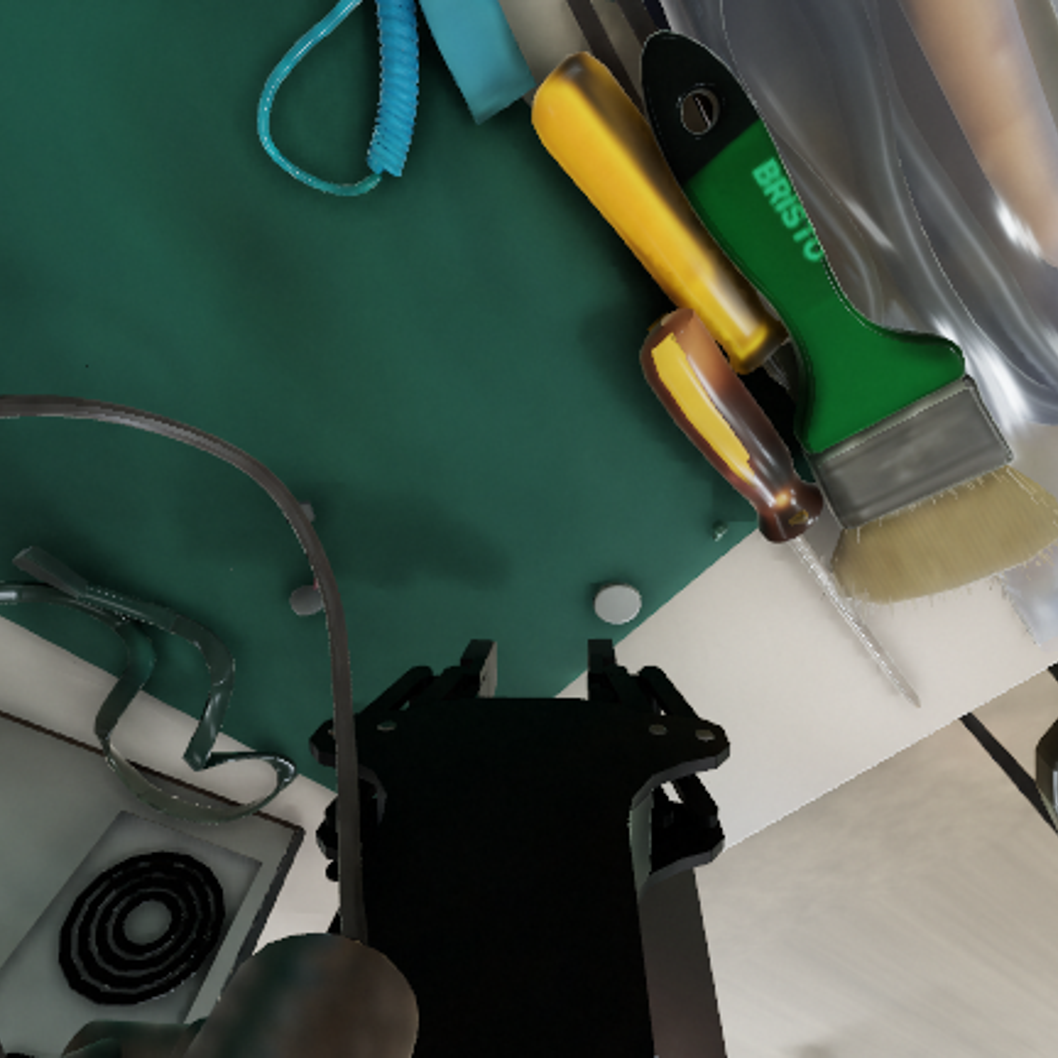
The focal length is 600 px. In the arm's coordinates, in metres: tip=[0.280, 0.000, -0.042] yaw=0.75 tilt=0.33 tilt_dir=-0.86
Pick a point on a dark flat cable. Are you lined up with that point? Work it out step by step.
Dark flat cable: at (55, 576)
Going straight down, the gripper lands at: (550, 572)
Offset right in the image ~ -0.191 m
Offset up in the image ~ 0.009 m
Image right, in the arm's axes = (cos(yaw), sin(yaw)) = (cos(0.75), sin(0.75)) = (0.732, 0.682)
Image up, in the arm's axes = (-sin(yaw), cos(yaw)) = (-0.682, 0.732)
Move = offset right * image right + offset up * image up = -0.191 * (0.732, 0.682) + 0.009 * (-0.682, 0.732) = (-0.146, -0.124) m
New position = tip + move = (0.280, 0.000) + (-0.146, -0.124) = (0.134, -0.124) m
Distance to move = sqrt((-0.146)**2 + (-0.124)**2) = 0.192 m
Lined up (within 0.02 m)? 0.192 >= 0.02, so no
